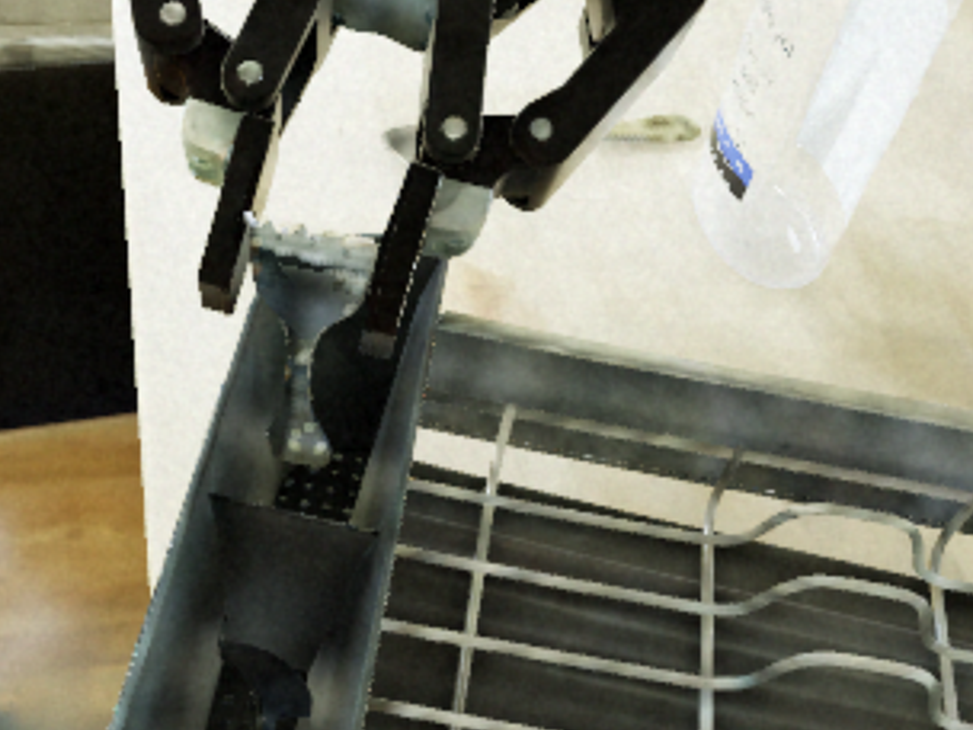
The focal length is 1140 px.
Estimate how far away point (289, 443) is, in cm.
35.9
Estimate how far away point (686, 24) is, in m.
0.247
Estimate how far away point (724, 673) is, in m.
0.416
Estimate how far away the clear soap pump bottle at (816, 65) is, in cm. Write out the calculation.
Actual size ≈ 8.6 cm
Endpoints: (743, 37), (911, 102)
Apparent size = sqrt((911 - 743)^2 + (102 - 37)^2) = 180 px
Distance from the camera = focal length * actual size / apparent size = 1140 * 8.6 / 180 = 54.5 cm
